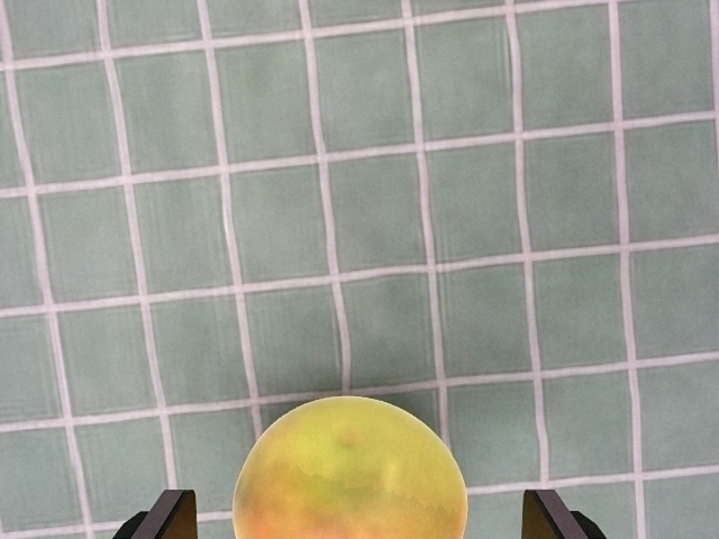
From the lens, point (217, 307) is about 0.20 m away.
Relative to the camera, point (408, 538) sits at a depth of 0.14 m.
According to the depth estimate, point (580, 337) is 0.20 m from the camera.
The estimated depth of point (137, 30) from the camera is 0.19 m.
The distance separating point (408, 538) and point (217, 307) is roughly 0.11 m.
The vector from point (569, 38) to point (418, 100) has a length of 0.06 m.
